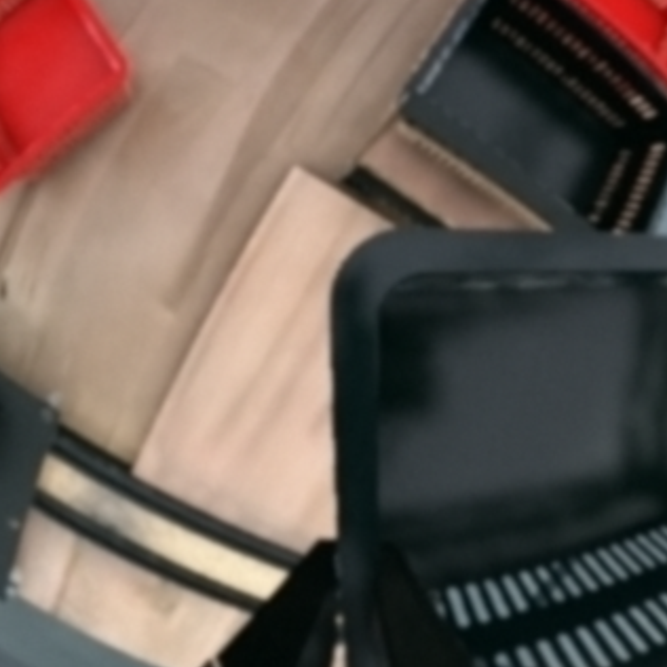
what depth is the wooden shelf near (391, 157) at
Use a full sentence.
Measured from the camera, the wooden shelf near (391, 157) is 27.0 cm away.
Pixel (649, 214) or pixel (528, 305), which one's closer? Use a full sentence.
Of pixel (528, 305) and pixel (649, 214), the shallower in depth is pixel (528, 305).
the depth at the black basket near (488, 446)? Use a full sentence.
The distance between the lens and the black basket near (488, 446) is 13.1 cm.
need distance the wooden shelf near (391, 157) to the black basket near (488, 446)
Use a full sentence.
The wooden shelf near (391, 157) and the black basket near (488, 446) sit about 19.4 cm from each other.
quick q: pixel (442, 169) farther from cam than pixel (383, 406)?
Yes
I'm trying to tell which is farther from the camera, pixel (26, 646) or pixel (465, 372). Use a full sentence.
When pixel (26, 646) and pixel (465, 372) are compared by camera distance, the farther is pixel (26, 646).
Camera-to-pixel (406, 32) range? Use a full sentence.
From where the picture was taken, pixel (406, 32) is about 29.6 cm away.
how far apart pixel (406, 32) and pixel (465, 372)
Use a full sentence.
Pixel (465, 372) lies at a distance from pixel (406, 32) of about 28.0 cm.
